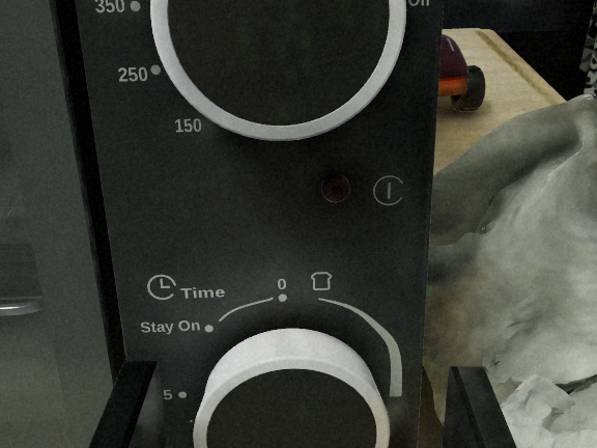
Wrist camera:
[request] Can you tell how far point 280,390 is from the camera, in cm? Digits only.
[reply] 15.3
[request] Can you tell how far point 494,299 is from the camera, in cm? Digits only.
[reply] 20.3
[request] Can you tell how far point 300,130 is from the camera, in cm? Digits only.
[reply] 13.0
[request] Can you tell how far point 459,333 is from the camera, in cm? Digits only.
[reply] 21.6
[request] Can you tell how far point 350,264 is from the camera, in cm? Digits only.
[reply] 16.2
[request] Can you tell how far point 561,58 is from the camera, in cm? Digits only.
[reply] 146.4
